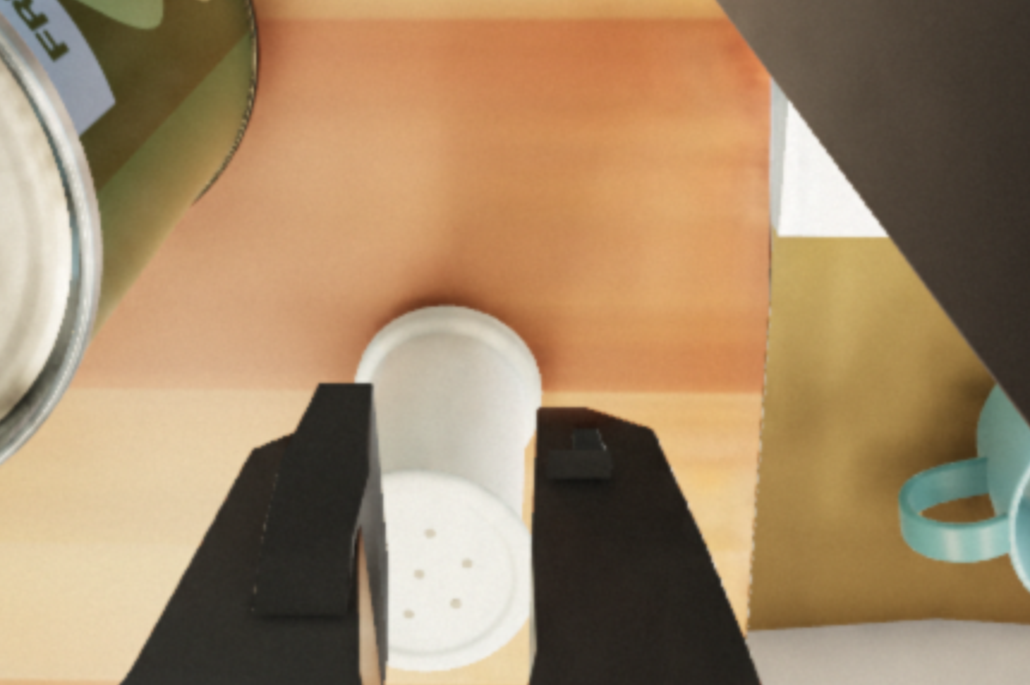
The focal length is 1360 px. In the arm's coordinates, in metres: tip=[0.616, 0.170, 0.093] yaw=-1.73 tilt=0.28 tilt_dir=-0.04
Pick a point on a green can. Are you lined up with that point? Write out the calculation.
Green can: pixel (147, 106)
Going straight down, the gripper lands at: (498, 168)
Error right in the picture ≈ -0.035 m
Error up in the picture ≈ 0.025 m
Picture right, in the arm's axes = (cos(yaw), sin(yaw)) = (cos(-1.73), sin(-1.73)) = (-0.159, -0.987)
Picture up, in the arm's axes = (-sin(yaw), cos(yaw)) = (0.987, -0.159)
Move = error right * picture right + error up * picture up = -0.035 * (-0.159, -0.987) + 0.025 * (0.987, -0.159) = (0.030, 0.031) m
Goal = tip + move = (0.616, 0.170) + (0.030, 0.031) = (0.646, 0.201) m
Length of the move = sqrt(0.030^2 + 0.031^2) = 0.043 m
Lined up (within 0.02 m)? 0.043 >= 0.02, so no
